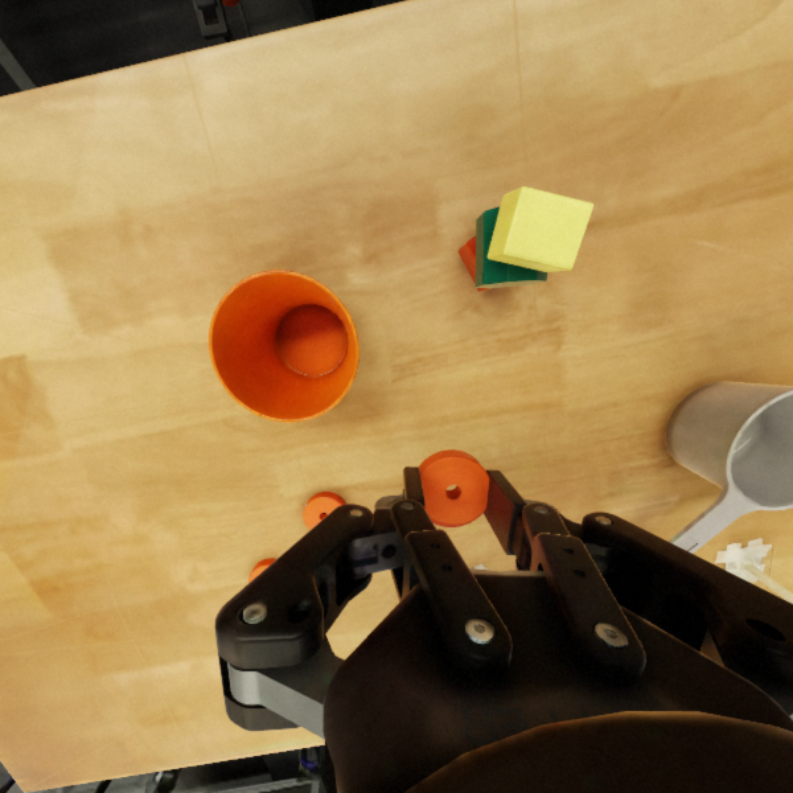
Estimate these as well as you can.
Tell me the width of the yellow cube at (537, 218) in the real world. No need to be exact. Spell it out. -> Four centimetres.
Which one is more in the foreground, the orange disc at (461, 504) or the orange cup at (284, 366)? -> The orange disc.
Does a 10 centimetres opening suffice to grasp the orange cup at (284, 366) across its width? Yes or no? -> Yes.
